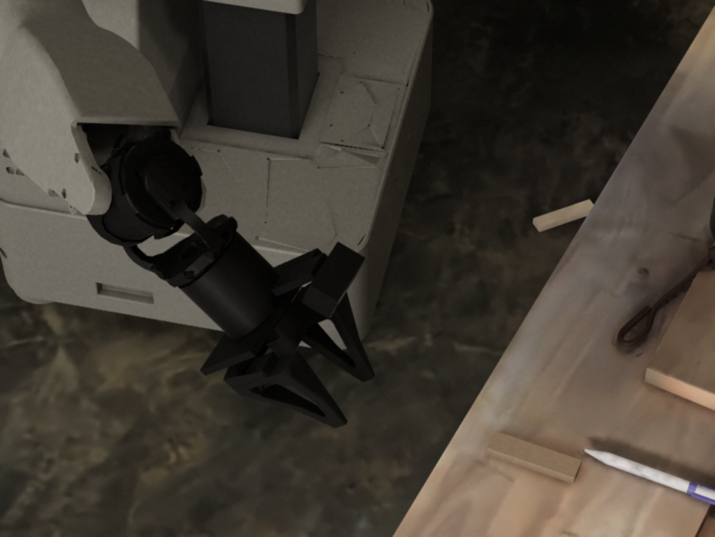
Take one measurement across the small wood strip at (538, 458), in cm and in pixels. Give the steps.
Physical size ≈ 7.1 cm
Endpoints: (490, 441), (578, 472)
Apparent size = √((578 - 490)² + (472 - 441)²) = 93 px
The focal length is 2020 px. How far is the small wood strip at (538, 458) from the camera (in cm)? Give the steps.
Depth = focal length × physical size / apparent size = 2020 × 7.1 / 93 = 154.2 cm
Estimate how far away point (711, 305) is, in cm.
161.0
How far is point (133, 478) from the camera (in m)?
2.56
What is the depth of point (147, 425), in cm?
261.4
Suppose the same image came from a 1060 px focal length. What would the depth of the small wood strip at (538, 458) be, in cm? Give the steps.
Depth = focal length × physical size / apparent size = 1060 × 7.1 / 93 = 80.9 cm
